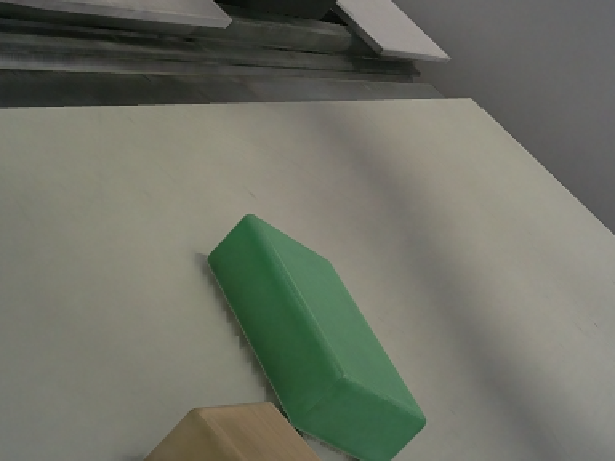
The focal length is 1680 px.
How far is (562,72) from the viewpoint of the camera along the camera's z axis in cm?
103.9

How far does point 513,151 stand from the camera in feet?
3.11

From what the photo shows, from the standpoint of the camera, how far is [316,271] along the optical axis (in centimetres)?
39.3

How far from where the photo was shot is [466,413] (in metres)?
0.46

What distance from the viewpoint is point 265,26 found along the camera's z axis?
712 mm

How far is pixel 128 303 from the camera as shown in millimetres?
340

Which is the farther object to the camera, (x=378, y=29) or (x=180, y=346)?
(x=378, y=29)

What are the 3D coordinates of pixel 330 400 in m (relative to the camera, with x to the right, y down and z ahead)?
(0.005, 0.036, 0.350)

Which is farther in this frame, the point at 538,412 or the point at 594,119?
the point at 594,119

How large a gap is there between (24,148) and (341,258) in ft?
0.47

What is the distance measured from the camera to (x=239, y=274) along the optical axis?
38.4 centimetres

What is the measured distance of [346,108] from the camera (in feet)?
2.23

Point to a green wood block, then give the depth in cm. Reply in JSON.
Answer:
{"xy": [284, 301], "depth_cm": 36.9}

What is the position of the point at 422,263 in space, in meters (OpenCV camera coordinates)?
(0.038, 0.011, 0.561)

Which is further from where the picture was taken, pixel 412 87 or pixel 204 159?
pixel 412 87

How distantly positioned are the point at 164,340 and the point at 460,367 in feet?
0.56

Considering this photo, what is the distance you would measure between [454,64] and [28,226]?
29.36 inches

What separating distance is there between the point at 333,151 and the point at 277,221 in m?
0.13
